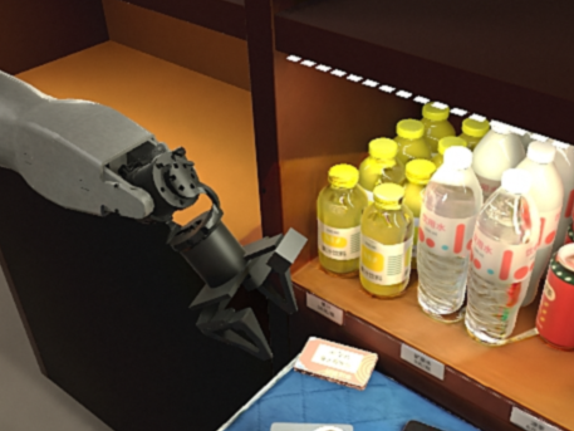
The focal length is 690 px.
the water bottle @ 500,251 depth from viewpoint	0.731 m
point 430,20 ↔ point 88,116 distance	0.375 m
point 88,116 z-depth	0.768 m
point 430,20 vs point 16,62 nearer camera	point 430,20
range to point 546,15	0.704 m
